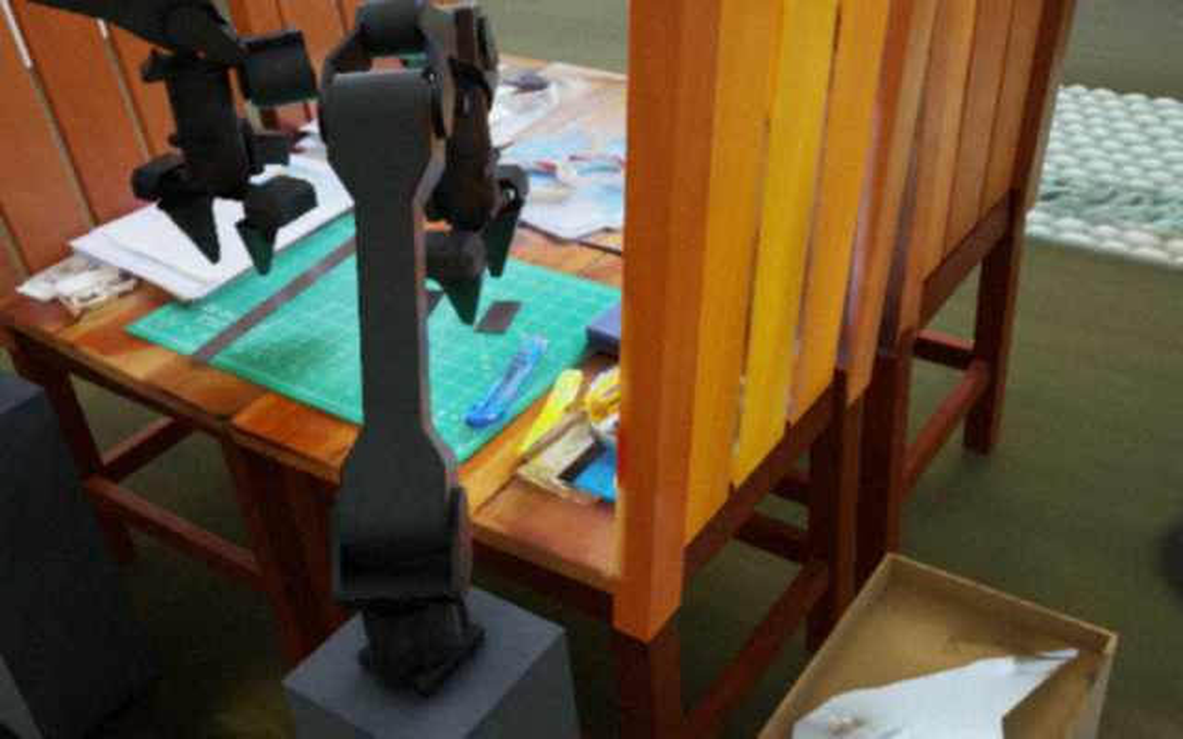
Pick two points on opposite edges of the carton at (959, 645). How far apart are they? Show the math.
Real size: about 22.9 cm
Endpoints: (823, 645), (1115, 645)
Size in pixels = 1115 - 823 = 292 px
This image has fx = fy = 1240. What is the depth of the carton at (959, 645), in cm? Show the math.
Distance from the camera = focal length * real size / size in pixels = 1240 * 22.9 / 292 = 97.2 cm
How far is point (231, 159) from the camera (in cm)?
114.5
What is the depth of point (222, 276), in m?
1.310
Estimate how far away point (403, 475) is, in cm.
79.2
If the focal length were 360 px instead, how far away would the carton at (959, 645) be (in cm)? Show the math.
Distance from the camera = focal length * real size / size in pixels = 360 * 22.9 / 292 = 28.2 cm
